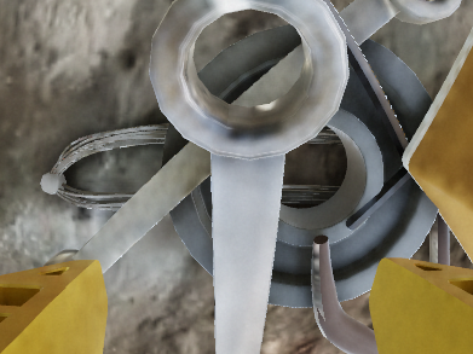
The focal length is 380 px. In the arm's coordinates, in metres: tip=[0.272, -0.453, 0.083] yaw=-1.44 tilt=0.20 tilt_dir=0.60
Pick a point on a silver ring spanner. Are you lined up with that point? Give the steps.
Silver ring spanner: at (242, 276)
Where the gripper would land: (244, 215)
Error right in the picture ≈ 0.000 m
Error up in the picture ≈ -0.027 m
Picture right, in the arm's axes = (cos(yaw), sin(yaw)) = (cos(-1.44), sin(-1.44)) = (0.130, -0.991)
Picture up, in the arm's axes = (-sin(yaw), cos(yaw)) = (0.991, 0.130)
Move = error right · picture right + error up · picture up = 0.000 · (0.130, -0.991) + (-0.027) · (0.991, 0.130) = (-0.027, -0.004) m
Target = tip + move = (0.272, -0.453) + (-0.027, -0.004) = (0.245, -0.457) m
Distance to move = √((-0.027)² + (-0.004)²) = 0.027 m
Lined up (within 0.02 m)? 0.027 ≥ 0.02, so no
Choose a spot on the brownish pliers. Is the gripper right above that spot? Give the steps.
Brownish pliers: at (359, 335)
Where the gripper would land: (244, 215)
Error right in the picture ≈ 0.060 m
Error up in the picture ≈ -0.068 m
Picture right, in the arm's axes = (cos(yaw), sin(yaw)) = (cos(-1.44), sin(-1.44)) = (0.130, -0.991)
Picture up, in the arm's axes = (-sin(yaw), cos(yaw)) = (0.991, 0.130)
Move = error right · picture right + error up · picture up = 0.060 · (0.130, -0.991) + (-0.068) · (0.991, 0.130) = (-0.060, -0.068) m
Target = tip + move = (0.272, -0.453) + (-0.060, -0.068) = (0.212, -0.521) m
Distance to move = √((-0.060)² + (-0.068)²) = 0.091 m
Lined up (within 0.02 m)? 0.091 ≥ 0.02, so no
